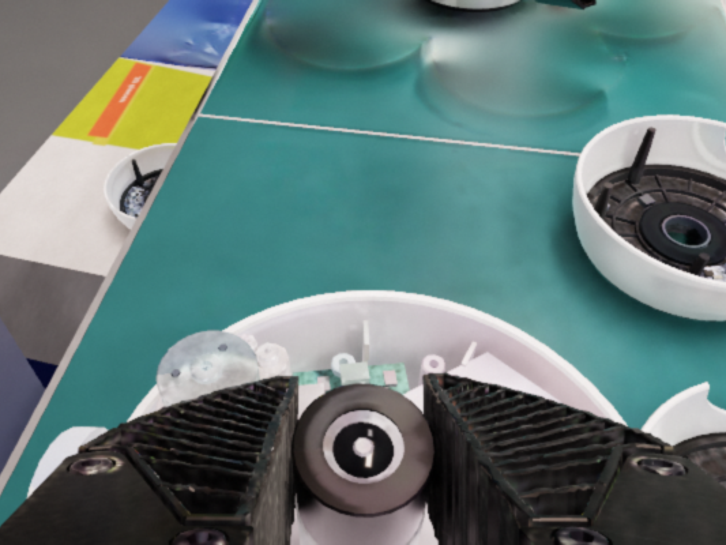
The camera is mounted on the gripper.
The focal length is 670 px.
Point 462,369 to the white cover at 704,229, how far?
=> The Euclidean distance from point 462,369 to the white cover at 704,229 measures 0.227 m.
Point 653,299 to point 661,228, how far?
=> The Euclidean distance from point 653,299 to point 661,228 measures 0.052 m.
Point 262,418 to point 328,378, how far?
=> The Euclidean distance from point 262,418 to point 328,378 measures 0.074 m.
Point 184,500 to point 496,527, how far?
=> The Euclidean distance from point 184,500 to point 496,527 measures 0.035 m.
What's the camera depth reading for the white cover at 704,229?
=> The z-distance from the camera to the white cover at 704,229 is 0.340 m.
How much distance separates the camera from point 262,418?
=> Measured from the camera, point 262,418 is 0.101 m away.
